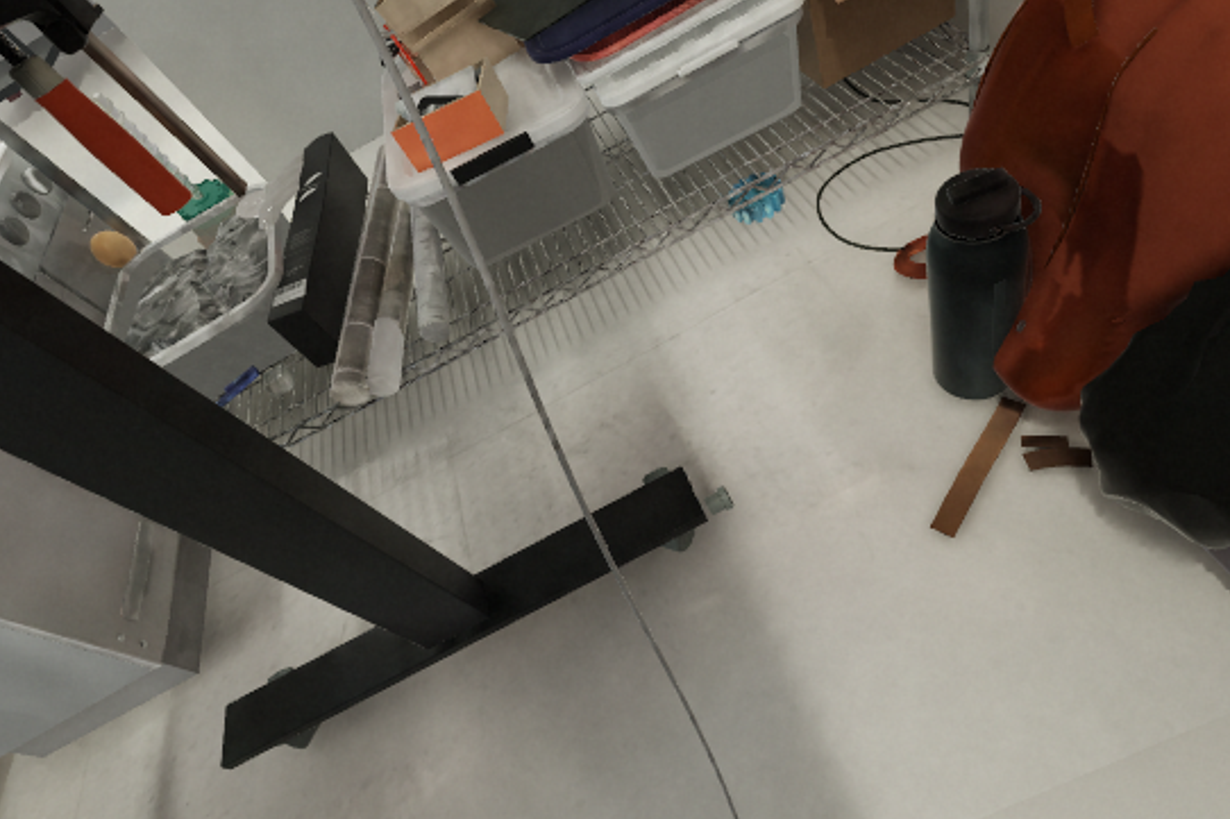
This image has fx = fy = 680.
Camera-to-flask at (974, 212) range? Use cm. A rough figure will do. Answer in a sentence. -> In camera coordinates, the flask at (974, 212) has a depth of 60 cm.
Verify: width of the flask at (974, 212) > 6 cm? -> Yes
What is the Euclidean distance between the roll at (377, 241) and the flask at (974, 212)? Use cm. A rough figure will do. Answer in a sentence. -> The straight-line distance between the roll at (377, 241) and the flask at (974, 212) is 90 cm.
